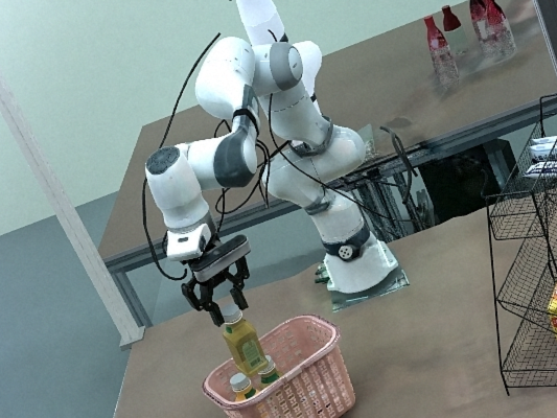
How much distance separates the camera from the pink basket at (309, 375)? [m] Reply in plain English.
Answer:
It's about 2.31 m away.
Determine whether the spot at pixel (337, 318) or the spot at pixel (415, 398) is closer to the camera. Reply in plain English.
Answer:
The spot at pixel (415, 398), by the look of it.
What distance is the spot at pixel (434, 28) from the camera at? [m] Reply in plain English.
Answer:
Its depth is about 3.70 m.
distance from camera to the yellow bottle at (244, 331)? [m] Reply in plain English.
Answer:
Roughly 2.25 m.
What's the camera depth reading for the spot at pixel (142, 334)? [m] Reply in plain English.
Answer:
3.09 m, roughly.
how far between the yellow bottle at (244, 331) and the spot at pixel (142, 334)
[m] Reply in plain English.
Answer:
Roughly 0.90 m in a straight line.
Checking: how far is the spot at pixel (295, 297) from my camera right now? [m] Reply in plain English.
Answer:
It's roughly 2.94 m from the lens.
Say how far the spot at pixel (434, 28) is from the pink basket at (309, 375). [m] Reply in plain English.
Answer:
Around 1.73 m.
